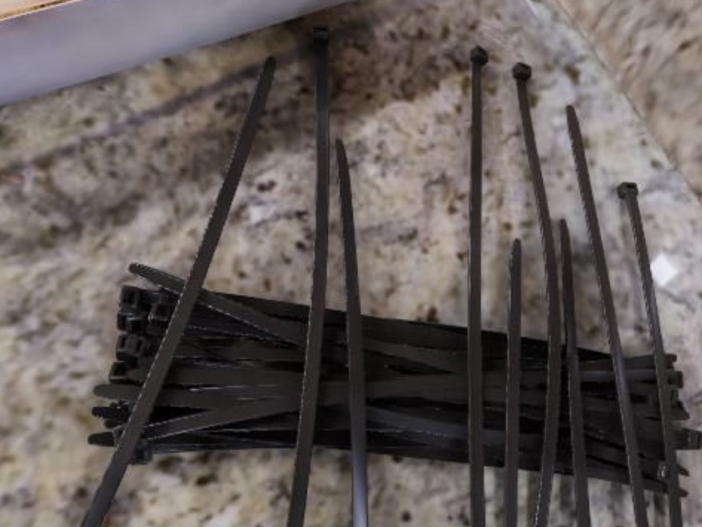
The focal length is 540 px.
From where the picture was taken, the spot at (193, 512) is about 0.161 m away.
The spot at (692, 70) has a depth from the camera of 0.222 m.
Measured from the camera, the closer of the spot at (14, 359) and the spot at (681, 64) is the spot at (14, 359).
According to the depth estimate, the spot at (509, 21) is 0.248 m from the camera.
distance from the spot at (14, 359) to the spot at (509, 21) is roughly 0.234 m
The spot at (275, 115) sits 0.207 m from the camera.
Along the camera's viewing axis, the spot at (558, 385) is 0.184 m out.
